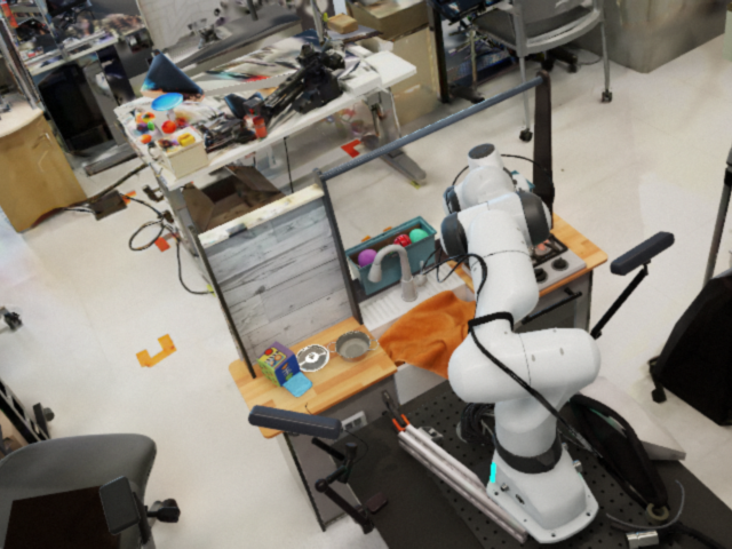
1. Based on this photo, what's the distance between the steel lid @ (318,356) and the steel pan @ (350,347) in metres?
It's about 0.09 meters.
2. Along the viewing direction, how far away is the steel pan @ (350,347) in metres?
About 2.08 meters.
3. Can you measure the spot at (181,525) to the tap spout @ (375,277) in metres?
That's roughly 1.08 meters.
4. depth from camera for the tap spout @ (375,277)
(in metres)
The depth is 2.06 meters.
